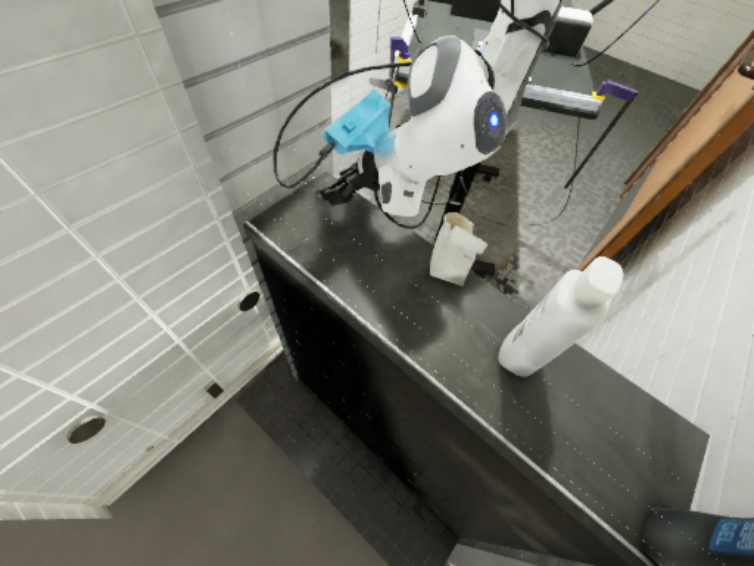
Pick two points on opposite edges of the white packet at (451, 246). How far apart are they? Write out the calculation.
Real span: about 6.8 cm
Edge pixels: (436, 241), (475, 255)
Span in the image = sqrt((475 - 436)^2 + (255 - 241)^2) = 41 px
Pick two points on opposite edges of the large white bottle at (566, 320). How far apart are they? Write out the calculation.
Real span: about 6.0 cm
Edge pixels: (543, 299), (582, 335)
Span in the image = sqrt((582 - 543)^2 + (335 - 299)^2) = 53 px
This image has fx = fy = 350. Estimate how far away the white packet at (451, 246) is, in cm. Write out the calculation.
Distance from the camera = focal length * real span / span in the image = 350 * 6.8 / 41 = 58.0 cm
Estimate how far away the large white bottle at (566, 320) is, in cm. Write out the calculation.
Distance from the camera = focal length * real span / span in the image = 350 * 6.0 / 53 = 39.6 cm
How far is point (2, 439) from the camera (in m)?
0.70
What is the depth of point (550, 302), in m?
0.41
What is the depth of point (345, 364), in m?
0.79
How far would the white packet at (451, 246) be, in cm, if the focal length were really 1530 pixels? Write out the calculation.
Distance from the camera = focal length * real span / span in the image = 1530 * 6.8 / 41 = 253.8 cm
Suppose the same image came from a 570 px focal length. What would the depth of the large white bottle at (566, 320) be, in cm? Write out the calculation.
Distance from the camera = focal length * real span / span in the image = 570 * 6.0 / 53 = 64.5 cm
